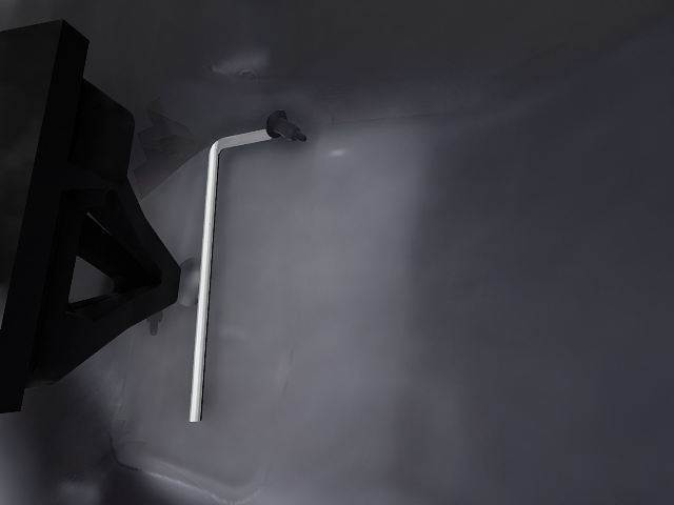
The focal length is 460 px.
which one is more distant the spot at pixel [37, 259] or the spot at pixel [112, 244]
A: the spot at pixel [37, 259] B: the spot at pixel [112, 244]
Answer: B: the spot at pixel [112, 244]
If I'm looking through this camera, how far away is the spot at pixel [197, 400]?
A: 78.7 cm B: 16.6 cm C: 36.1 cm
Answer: B: 16.6 cm
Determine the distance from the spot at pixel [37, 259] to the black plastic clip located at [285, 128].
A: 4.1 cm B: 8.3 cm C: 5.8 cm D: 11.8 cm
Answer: D: 11.8 cm
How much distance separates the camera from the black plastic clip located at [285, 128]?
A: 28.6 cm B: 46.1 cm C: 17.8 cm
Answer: C: 17.8 cm
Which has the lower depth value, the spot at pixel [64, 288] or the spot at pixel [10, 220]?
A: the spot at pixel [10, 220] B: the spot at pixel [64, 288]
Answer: A: the spot at pixel [10, 220]
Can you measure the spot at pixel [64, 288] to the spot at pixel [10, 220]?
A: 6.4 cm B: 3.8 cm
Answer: B: 3.8 cm
